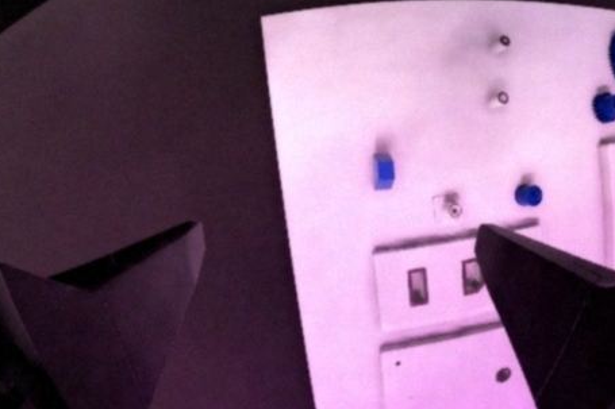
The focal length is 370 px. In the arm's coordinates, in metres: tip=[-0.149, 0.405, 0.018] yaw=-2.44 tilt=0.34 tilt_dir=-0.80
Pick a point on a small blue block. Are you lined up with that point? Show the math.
Small blue block: pixel (380, 172)
Spot straight below the gripper: (334, 211)
Error right in the picture ≈ 0.024 m
Error up in the picture ≈ 0.023 m
Picture right, in the arm's axes = (cos(yaw), sin(yaw)) = (cos(-2.44), sin(-2.44)) = (-0.764, -0.645)
Picture up, in the arm's axes = (-sin(yaw), cos(yaw)) = (0.645, -0.764)
Move = error right × picture right + error up × picture up = 0.024 × (-0.764, -0.645) + 0.023 × (0.645, -0.764) = (-0.004, -0.033) m
Target = tip + move = (-0.149, 0.405) + (-0.004, -0.033) = (-0.153, 0.372) m
Distance to move = √((-0.004)² + (-0.033)²) = 0.033 m
Lined up (within 0.02 m)? 0.033 ≥ 0.02, so no
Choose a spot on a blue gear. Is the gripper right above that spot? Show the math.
Blue gear: pixel (607, 110)
Spot straight below the gripper: (334, 211)
Error right in the picture ≈ 0.197 m
Error up in the picture ≈ 0.074 m
Picture right, in the arm's axes = (cos(yaw), sin(yaw)) = (cos(-2.44), sin(-2.44)) = (-0.764, -0.645)
Picture up, in the arm's axes = (-sin(yaw), cos(yaw)) = (0.645, -0.764)
Move = error right × picture right + error up × picture up = 0.197 × (-0.764, -0.645) + 0.074 × (0.645, -0.764) = (-0.103, -0.184) m
Target = tip + move = (-0.149, 0.405) + (-0.103, -0.184) = (-0.252, 0.221) m
Distance to move = √((-0.103)² + (-0.184)²) = 0.211 m
Lined up (within 0.02 m)? 0.211 ≥ 0.02, so no
